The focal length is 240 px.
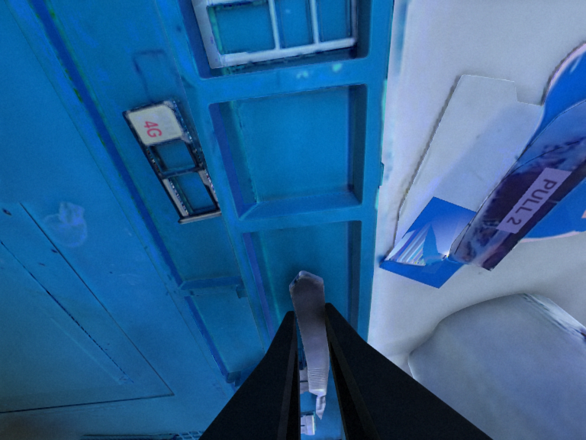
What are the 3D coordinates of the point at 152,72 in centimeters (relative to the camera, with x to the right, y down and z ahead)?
(-3.8, -4.0, 6.6)

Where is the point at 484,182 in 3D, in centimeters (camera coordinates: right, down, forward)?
(6.9, -1.4, 8.8)

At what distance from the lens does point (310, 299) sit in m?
0.100

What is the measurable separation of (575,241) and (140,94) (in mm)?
178

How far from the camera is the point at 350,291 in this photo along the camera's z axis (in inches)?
4.56

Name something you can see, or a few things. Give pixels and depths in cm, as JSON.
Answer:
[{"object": "sim tray", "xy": [151, 125], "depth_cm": 7.0}, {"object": "blue card", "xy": [445, 220], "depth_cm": 9.6}]

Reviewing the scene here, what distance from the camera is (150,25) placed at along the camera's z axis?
0.061m

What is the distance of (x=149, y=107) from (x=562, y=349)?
7.05 inches

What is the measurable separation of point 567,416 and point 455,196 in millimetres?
89

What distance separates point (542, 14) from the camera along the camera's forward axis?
0.065 metres

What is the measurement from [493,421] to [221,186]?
0.144 metres

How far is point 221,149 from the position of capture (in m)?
0.070

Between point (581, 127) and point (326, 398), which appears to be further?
point (326, 398)

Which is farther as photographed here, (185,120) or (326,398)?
(326,398)

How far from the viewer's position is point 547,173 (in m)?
0.086

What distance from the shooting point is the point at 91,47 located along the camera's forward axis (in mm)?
63

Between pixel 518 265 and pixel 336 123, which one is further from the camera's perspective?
pixel 518 265

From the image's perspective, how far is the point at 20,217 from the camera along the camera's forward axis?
8.9cm
